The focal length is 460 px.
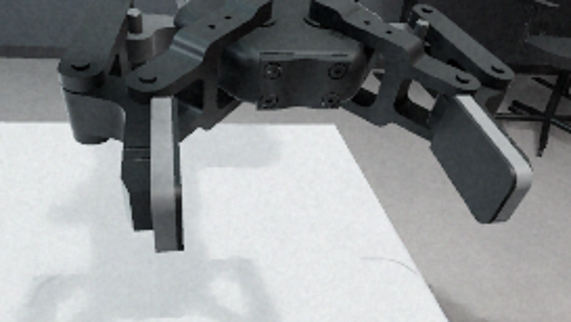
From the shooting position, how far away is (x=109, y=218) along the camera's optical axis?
1.310ft

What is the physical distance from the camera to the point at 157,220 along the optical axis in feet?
0.336

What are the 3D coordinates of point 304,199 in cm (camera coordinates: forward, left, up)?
(44.9, -2.0, -3.7)

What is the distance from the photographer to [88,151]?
0.494 metres

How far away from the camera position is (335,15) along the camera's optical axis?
163 millimetres

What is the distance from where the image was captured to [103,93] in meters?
0.130

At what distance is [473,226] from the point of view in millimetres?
1726

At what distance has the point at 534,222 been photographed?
1.783 m

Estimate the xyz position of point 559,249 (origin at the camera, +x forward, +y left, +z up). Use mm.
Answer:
(1646, -1002, -319)

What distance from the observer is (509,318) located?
4.395 ft

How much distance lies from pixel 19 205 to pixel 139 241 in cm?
11.8

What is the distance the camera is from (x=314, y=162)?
1.691ft

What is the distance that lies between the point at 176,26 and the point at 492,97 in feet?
0.376

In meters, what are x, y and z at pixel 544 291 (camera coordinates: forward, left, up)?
(1.451, -0.835, -0.414)
